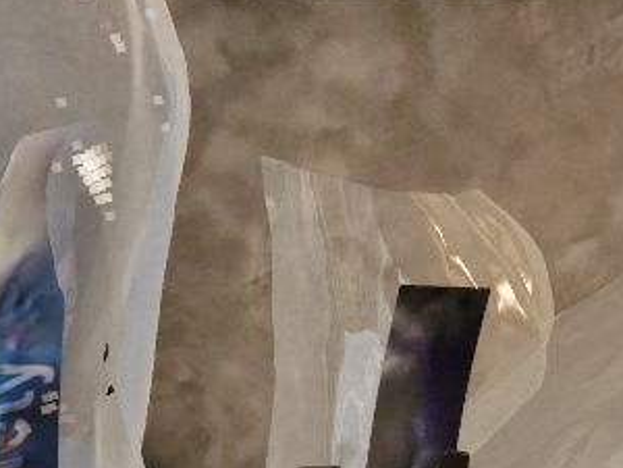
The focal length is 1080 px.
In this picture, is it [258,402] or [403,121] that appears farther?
[258,402]

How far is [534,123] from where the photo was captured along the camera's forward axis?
24.4cm

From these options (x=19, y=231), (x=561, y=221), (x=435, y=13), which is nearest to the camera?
(x=19, y=231)

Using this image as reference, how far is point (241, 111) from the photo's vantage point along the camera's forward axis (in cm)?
23.5

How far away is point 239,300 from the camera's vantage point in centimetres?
25.1

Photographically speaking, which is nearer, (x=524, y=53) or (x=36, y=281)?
(x=36, y=281)

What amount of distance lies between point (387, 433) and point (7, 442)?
72 millimetres

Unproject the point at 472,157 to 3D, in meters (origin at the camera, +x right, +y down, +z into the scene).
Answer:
(0.036, -0.017, 0.245)

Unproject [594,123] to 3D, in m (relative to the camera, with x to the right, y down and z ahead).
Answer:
(0.064, -0.025, 0.246)

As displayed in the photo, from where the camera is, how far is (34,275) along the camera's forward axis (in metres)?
0.180

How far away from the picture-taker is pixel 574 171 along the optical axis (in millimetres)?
249

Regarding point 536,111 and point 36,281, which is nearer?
point 36,281

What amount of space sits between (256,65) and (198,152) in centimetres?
2.3

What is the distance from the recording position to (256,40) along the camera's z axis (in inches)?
9.03

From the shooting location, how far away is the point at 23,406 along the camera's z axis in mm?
189

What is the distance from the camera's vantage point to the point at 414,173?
0.245 metres

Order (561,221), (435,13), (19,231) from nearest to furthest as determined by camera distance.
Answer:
(19,231) < (435,13) < (561,221)

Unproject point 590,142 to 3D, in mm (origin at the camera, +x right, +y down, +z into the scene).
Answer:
(64, -21, 247)

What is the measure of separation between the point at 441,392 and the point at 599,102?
0.262ft

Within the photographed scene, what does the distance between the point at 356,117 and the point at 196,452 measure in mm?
91

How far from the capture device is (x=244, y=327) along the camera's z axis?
9.98 inches

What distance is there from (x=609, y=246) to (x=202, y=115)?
0.102 m

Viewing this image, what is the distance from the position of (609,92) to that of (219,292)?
9.9 centimetres
